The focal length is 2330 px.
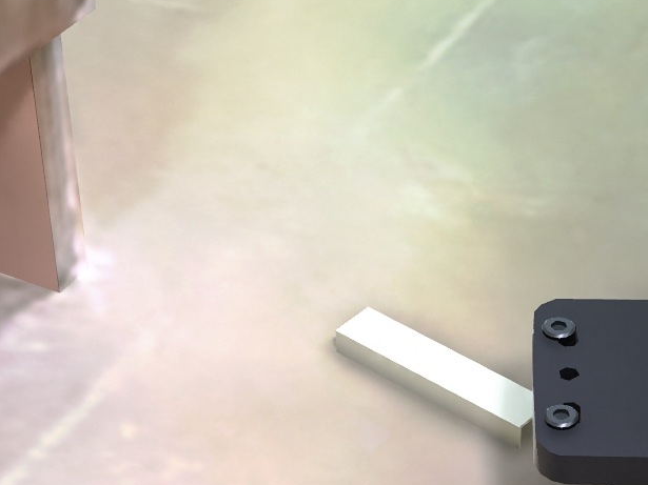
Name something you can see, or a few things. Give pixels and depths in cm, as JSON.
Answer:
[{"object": "small white block", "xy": [379, 350], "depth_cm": 74.0}]

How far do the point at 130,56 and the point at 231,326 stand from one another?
17.8 centimetres

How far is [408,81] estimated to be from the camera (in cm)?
88.5

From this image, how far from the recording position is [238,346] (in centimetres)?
75.9

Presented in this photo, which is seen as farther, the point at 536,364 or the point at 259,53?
the point at 259,53

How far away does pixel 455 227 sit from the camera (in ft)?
2.650

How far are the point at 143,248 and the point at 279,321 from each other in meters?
0.064

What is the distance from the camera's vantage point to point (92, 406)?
0.737 m

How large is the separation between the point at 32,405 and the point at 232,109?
0.588 feet

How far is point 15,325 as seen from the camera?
2.532 ft

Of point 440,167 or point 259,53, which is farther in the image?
point 259,53

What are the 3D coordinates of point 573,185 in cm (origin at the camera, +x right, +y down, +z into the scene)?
(8.9, -2.0, 82.6)

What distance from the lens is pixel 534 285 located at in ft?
2.558

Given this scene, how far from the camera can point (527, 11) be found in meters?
0.925

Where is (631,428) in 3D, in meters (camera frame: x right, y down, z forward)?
(0.084, 0.051, 0.633)

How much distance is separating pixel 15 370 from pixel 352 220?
135mm

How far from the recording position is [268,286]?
78.4 centimetres

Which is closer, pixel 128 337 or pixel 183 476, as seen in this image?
pixel 183 476
